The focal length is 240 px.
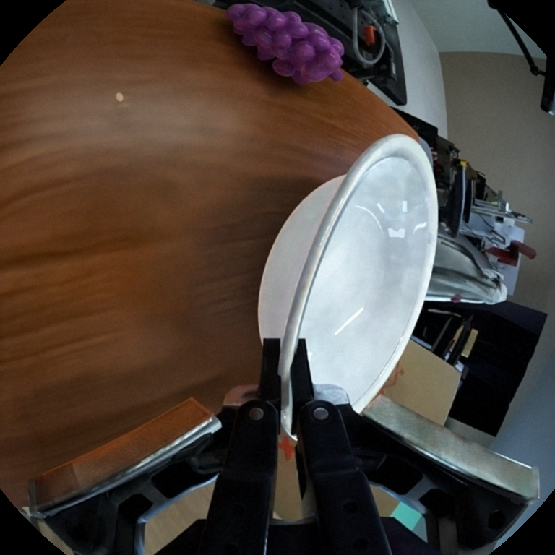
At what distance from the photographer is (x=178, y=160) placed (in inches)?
3.92

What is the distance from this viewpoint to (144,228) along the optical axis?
0.099 meters

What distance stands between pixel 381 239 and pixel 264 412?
0.646 ft

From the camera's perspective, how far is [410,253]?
20.4cm

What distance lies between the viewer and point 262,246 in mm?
150

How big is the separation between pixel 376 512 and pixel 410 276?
220 mm

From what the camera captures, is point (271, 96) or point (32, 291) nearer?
point (32, 291)

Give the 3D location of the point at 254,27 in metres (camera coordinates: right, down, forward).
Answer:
(-0.012, -0.135, 0.079)

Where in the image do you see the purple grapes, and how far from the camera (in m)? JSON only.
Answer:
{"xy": [303, 48], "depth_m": 0.086}

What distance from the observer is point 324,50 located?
3.50 inches

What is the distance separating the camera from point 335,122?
6.43 inches

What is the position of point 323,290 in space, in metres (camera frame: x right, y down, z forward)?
(0.039, 0.011, 0.200)

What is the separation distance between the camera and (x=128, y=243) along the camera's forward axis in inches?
3.75

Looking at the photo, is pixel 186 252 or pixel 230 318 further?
pixel 230 318

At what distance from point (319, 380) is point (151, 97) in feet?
0.710

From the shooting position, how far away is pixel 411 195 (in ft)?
0.524

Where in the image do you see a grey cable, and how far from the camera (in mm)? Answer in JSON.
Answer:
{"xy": [374, 60], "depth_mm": 202}

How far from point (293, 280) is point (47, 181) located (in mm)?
115

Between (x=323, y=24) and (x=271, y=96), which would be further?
(x=323, y=24)
